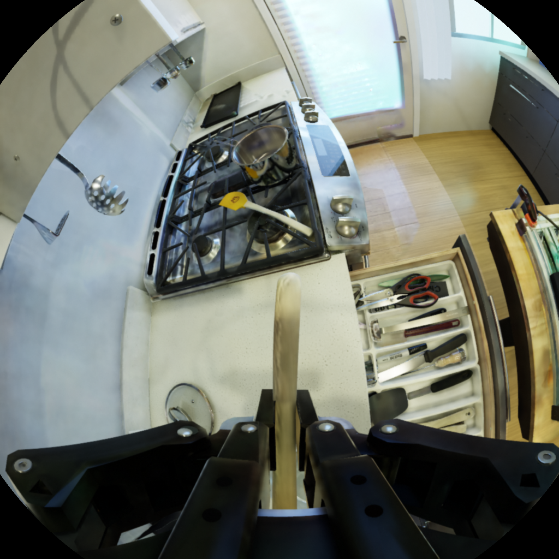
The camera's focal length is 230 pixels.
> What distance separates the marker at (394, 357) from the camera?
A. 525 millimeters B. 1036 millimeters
A
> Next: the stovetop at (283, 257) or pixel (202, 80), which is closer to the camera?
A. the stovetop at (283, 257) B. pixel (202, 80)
A
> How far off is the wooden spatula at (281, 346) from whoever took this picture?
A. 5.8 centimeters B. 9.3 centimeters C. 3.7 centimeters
B
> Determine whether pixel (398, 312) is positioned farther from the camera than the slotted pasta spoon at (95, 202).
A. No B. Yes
B
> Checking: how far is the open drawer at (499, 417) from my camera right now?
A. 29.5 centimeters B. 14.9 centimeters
A
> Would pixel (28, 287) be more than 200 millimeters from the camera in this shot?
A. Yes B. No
A
